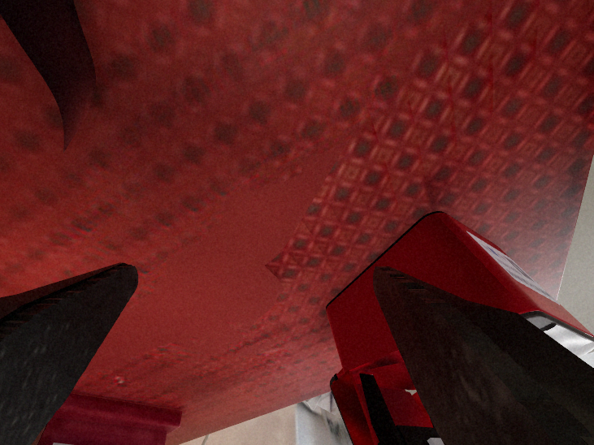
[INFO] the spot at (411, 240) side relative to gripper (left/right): right
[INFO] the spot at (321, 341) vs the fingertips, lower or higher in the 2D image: lower
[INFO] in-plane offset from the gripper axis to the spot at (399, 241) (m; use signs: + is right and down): (0.111, 0.047)
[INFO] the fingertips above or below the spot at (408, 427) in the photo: above
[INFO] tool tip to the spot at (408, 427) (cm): 22.0
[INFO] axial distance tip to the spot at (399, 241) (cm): 15.2
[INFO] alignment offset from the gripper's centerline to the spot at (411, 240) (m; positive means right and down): (0.117, 0.042)
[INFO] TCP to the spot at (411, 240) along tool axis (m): 0.142
